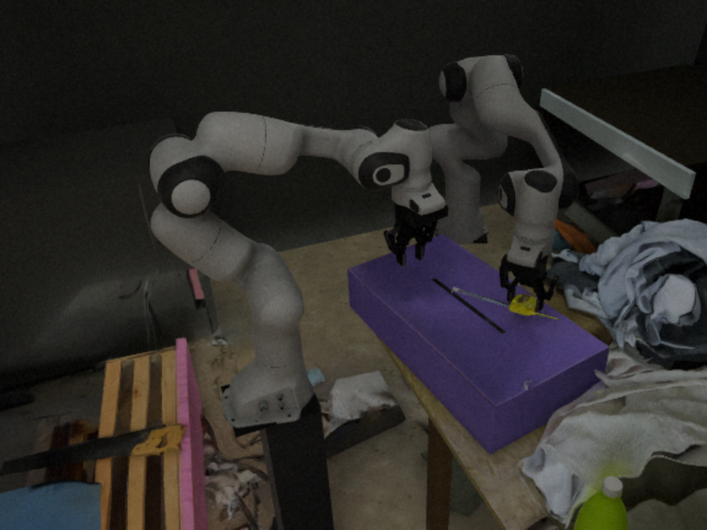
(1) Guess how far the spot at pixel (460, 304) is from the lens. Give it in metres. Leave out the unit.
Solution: 1.66
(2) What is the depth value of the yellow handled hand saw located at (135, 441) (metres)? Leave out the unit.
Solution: 2.04
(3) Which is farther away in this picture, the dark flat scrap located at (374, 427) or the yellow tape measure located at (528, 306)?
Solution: dark flat scrap
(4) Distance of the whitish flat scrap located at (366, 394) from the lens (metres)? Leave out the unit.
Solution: 2.58
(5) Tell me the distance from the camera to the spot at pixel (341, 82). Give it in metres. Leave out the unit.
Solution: 3.13
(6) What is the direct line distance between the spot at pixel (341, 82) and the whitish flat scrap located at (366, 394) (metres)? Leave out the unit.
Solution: 1.49
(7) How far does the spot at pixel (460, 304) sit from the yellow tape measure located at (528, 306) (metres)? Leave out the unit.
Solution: 0.18
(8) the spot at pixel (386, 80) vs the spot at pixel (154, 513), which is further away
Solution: spot at pixel (386, 80)
